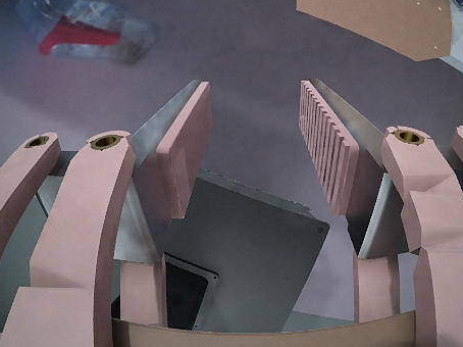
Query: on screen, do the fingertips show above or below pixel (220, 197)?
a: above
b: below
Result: a
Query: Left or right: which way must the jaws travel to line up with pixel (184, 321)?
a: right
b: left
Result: b
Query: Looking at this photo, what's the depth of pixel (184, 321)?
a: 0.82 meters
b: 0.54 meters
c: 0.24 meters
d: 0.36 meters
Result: d
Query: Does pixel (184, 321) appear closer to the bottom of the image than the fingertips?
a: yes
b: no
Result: a
